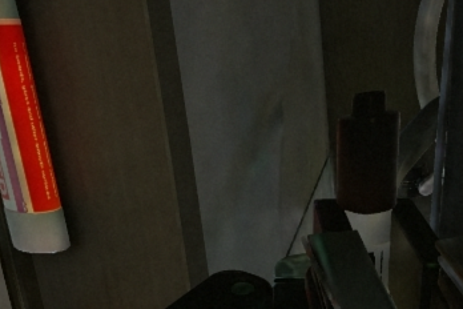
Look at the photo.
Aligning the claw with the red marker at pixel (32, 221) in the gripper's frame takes 4.3in to the left and 1.0in down.
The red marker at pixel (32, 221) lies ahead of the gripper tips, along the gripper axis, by 2.1in.
